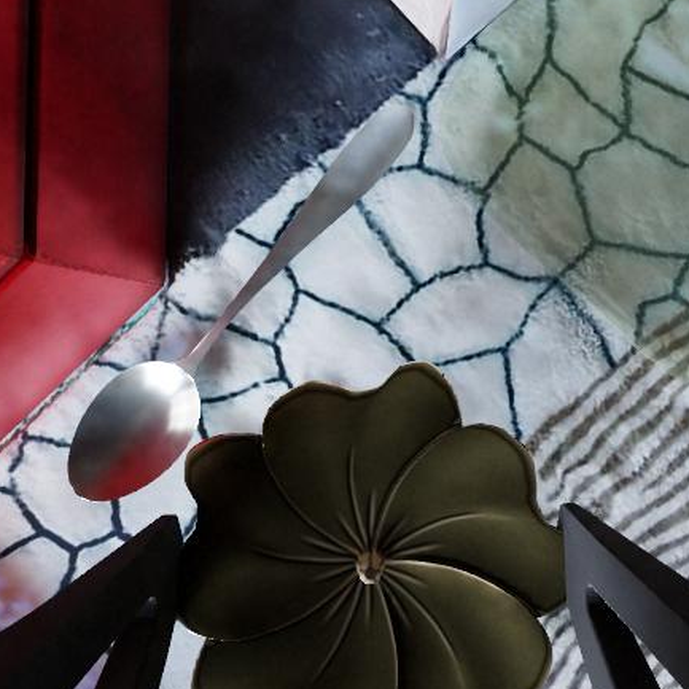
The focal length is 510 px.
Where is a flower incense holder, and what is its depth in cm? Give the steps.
Position in the image: (349, 513)
Endpoints: (194, 529), (560, 529)
Size in the image = 560 − 194 = 366 px
Real size ≈ 7.3 cm
Depth = focal length × real size / size in the image = 510 × 7.3 / 366 = 10.2 cm
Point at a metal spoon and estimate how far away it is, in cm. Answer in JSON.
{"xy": [132, 432], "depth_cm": 13.3}
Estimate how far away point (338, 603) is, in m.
0.105
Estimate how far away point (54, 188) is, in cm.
8.6
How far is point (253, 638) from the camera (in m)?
0.102
